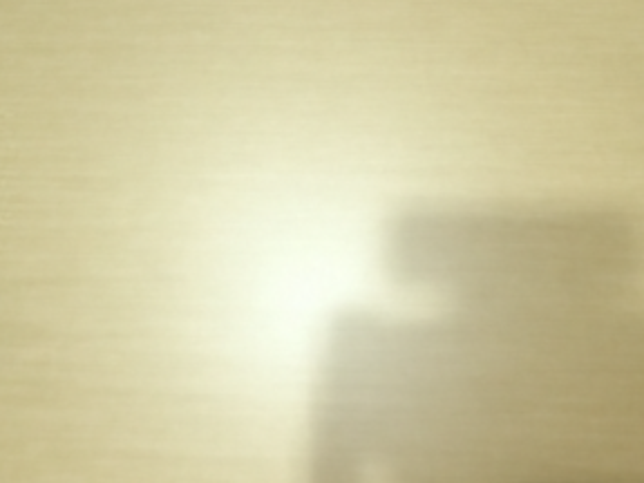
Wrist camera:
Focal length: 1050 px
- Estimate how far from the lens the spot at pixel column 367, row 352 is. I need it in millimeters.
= 460
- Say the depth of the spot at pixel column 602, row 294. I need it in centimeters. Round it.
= 47
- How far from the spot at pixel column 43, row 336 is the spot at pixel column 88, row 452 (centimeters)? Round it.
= 6
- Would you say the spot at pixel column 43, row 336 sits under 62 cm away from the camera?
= yes
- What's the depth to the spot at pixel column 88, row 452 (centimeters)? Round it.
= 44
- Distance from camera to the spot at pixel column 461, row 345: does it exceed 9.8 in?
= yes
